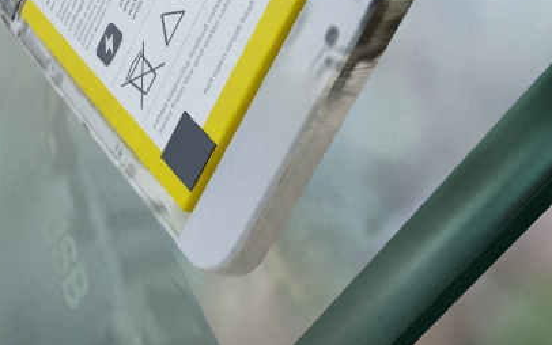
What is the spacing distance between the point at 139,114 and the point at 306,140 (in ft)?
0.151

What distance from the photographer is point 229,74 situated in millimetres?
186

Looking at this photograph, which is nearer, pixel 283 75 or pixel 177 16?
pixel 283 75

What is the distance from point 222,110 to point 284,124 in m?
0.016

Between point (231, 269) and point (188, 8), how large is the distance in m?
0.053

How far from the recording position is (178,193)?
0.191 meters

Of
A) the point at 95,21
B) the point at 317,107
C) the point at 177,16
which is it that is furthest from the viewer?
the point at 95,21

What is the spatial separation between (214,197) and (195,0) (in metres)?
0.040

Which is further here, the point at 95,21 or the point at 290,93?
the point at 95,21

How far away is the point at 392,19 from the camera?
167mm

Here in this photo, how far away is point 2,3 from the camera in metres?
0.260

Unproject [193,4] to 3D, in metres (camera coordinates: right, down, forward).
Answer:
(-0.016, -0.033, 0.197)

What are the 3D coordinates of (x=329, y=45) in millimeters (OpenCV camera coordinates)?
(9, -22, 170)

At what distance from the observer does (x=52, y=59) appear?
0.240 metres

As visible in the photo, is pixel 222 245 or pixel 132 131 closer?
pixel 222 245

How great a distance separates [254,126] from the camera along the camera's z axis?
0.180 m

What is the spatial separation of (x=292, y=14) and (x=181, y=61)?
30mm

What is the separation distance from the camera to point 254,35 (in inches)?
7.19

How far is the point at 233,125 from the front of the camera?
184 millimetres

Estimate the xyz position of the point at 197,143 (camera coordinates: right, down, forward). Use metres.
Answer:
(-0.015, -0.005, 0.189)

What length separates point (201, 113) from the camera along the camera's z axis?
19.0cm

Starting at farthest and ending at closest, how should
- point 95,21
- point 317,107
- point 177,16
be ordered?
point 95,21 → point 177,16 → point 317,107

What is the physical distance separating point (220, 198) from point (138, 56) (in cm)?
4.2
